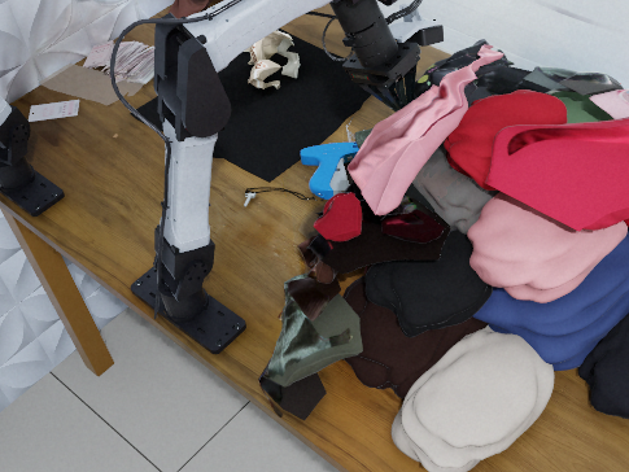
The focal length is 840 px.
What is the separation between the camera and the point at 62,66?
1.765 metres

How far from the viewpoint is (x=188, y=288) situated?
3.991 feet

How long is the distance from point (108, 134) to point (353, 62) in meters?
0.621

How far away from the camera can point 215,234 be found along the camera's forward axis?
1.408 meters

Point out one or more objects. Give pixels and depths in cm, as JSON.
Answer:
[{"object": "pink garment", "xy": [381, 154], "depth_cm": 115.4}, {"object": "beige garment", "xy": [518, 387], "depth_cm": 108.9}, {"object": "flat beige scrap", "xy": [69, 74], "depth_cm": 174.5}]

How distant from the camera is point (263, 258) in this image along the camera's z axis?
4.468ft

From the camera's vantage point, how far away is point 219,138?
5.126ft

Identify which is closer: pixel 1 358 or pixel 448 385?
pixel 448 385

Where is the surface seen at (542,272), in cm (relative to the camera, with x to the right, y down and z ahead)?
(29.9, 4.8, 109.6)

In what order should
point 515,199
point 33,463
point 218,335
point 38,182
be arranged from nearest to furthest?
point 515,199 < point 218,335 < point 38,182 < point 33,463

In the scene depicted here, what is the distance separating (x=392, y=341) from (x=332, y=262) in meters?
0.138

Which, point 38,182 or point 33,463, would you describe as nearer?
point 38,182

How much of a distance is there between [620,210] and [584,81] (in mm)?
275

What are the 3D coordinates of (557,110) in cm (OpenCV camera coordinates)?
(34.9, -18.0, 120.2)

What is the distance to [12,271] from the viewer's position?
6.279 ft

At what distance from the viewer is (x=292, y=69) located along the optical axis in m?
1.639

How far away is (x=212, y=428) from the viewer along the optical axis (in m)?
2.017

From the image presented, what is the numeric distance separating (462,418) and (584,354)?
20.8 cm
